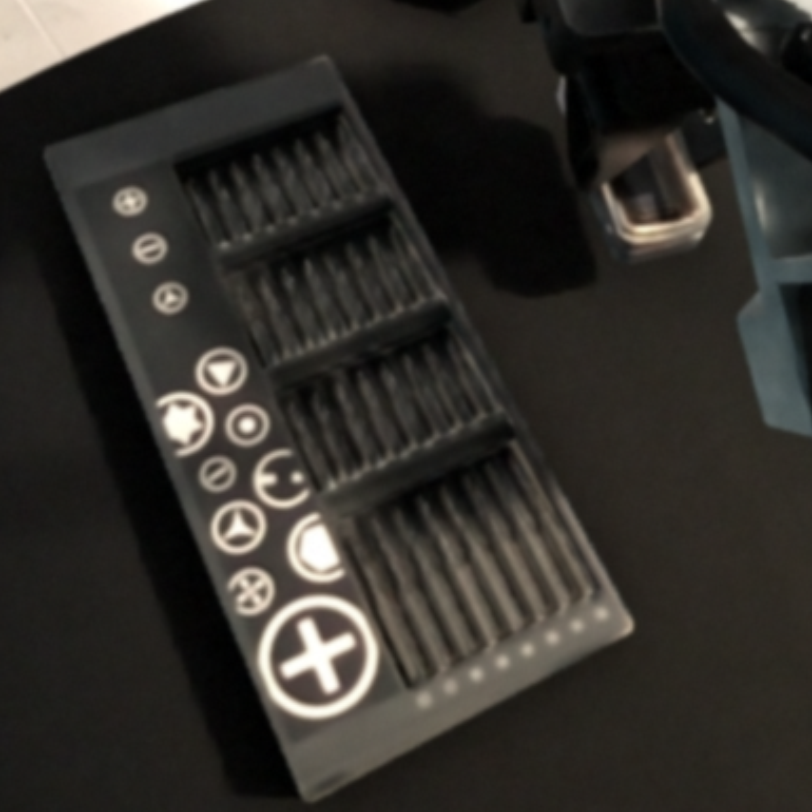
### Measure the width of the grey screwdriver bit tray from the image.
0.090 metres wide.

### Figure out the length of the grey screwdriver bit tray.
Somewhere around 0.193 metres.

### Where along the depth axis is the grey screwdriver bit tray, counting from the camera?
Approximately 0.284 metres.

